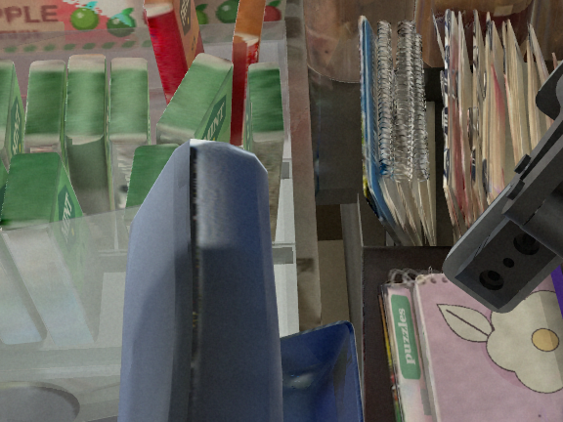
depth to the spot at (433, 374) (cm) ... 74.1
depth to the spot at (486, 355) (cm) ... 74.9
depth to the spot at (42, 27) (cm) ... 46.6
